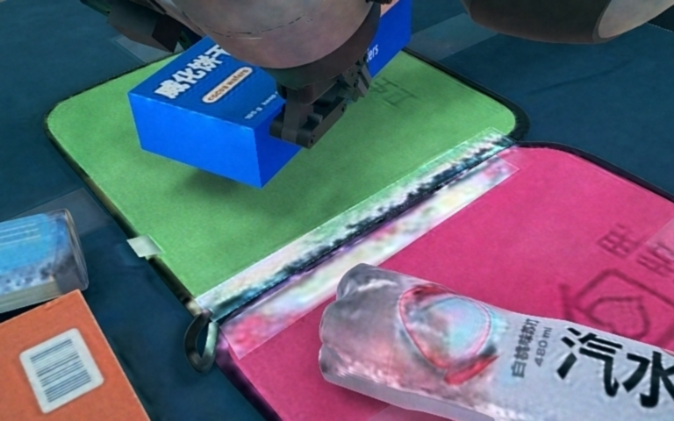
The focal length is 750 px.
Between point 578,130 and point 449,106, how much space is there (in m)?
0.10

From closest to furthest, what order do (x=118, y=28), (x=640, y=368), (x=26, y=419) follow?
(x=640, y=368) → (x=26, y=419) → (x=118, y=28)

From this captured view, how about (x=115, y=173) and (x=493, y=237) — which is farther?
(x=115, y=173)

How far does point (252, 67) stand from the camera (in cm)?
48.3

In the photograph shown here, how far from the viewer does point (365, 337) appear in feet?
1.14

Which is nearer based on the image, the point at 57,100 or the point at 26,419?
the point at 26,419

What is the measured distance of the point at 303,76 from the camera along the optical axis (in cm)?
36.7

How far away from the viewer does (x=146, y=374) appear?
0.41 meters

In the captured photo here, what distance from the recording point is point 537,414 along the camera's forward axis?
320 millimetres

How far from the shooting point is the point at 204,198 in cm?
51.7

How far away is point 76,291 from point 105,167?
17.3cm

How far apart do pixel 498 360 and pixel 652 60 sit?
409mm

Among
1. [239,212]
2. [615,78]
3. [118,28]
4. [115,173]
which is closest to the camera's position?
[118,28]

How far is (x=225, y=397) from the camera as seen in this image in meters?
0.39

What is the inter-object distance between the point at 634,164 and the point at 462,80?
0.16 meters

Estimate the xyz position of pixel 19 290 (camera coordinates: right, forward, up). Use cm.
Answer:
(-17.9, 42.2, -4.5)

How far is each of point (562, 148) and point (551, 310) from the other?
6.26 inches

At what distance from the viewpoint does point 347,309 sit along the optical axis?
1.159 ft

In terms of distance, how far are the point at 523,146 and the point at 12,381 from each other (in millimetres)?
369

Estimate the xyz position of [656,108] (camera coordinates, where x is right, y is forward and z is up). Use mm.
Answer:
(247, 579, 79)

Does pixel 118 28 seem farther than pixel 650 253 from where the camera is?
No

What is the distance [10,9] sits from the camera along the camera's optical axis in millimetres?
776

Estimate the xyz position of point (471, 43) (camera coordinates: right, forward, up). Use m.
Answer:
(0.121, 0.672, 0.150)
